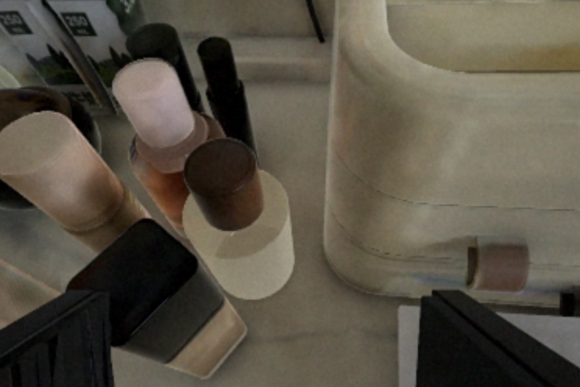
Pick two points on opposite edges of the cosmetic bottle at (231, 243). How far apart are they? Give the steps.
Actual size ≈ 4.6 cm
Edges: (199, 255), (289, 224)
Size in the image = √((289 − 199)² + (255 − 224)²) = 95 px
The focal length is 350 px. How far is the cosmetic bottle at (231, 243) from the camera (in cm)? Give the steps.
Depth = focal length × actual size ÷ size in the image = 350 × 4.6 ÷ 95 = 16.9 cm
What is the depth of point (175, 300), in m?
0.117
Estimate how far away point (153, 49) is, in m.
0.188
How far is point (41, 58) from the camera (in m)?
0.263
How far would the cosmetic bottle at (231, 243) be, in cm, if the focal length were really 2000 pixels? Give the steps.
Depth = focal length × actual size ÷ size in the image = 2000 × 4.6 ÷ 95 = 96.8 cm
